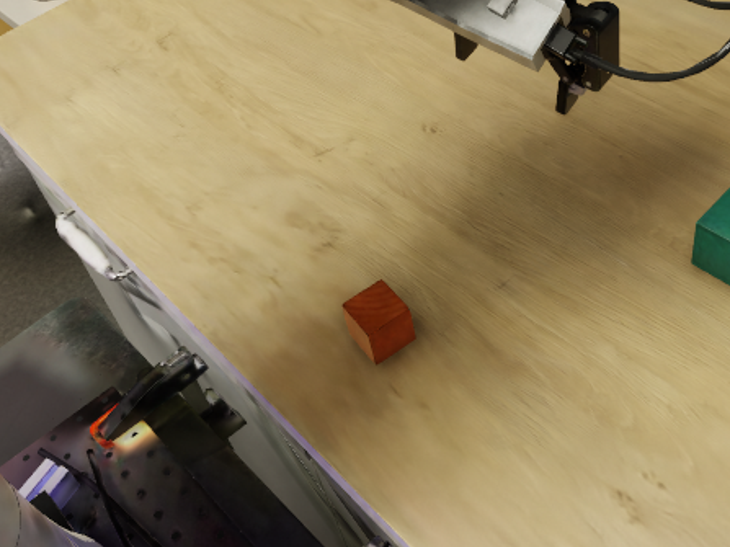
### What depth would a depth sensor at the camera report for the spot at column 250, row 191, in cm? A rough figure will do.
around 86 centimeters

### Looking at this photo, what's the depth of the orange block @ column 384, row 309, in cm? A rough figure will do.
around 70 centimeters

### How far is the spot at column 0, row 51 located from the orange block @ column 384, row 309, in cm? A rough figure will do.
around 66 centimeters

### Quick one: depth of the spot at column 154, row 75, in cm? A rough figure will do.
around 100 centimeters

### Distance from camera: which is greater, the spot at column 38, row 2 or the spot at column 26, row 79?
the spot at column 38, row 2

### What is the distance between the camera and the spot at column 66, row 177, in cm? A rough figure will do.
around 92 centimeters

